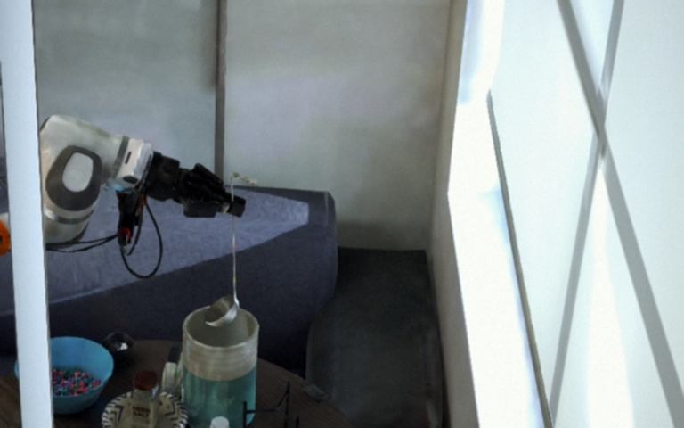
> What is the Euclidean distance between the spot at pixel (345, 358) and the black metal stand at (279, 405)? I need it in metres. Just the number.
1.05
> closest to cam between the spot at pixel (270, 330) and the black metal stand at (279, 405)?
black metal stand at (279, 405)
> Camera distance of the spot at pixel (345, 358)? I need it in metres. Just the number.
4.07
